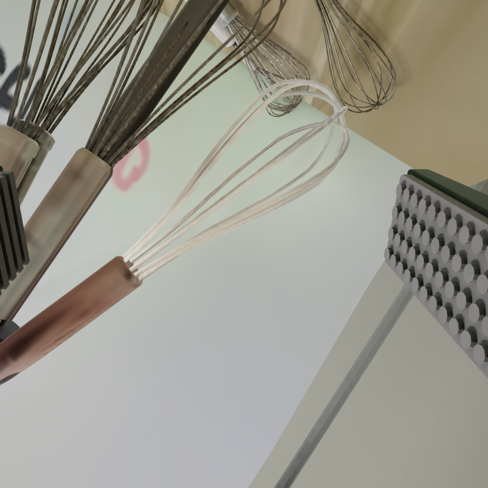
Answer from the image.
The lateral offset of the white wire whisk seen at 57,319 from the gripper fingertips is 7.4 centimeters to the left.
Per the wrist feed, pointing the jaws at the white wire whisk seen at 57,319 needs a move down.
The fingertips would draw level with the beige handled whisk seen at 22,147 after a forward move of 13.0 centimeters.
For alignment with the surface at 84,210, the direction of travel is left.
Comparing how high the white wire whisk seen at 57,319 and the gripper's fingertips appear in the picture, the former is lower.
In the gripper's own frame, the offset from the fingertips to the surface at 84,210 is 6.0 centimeters to the left, 3.3 centimeters down and 10.0 centimeters forward.
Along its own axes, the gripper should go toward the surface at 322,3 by 11.5 centimeters to the right and 8.2 centimeters up.
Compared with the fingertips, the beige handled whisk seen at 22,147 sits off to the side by 9.6 centimeters to the left.
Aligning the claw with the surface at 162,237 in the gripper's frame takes 2.4 centimeters to the left and 5.0 centimeters down.
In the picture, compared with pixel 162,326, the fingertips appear higher.
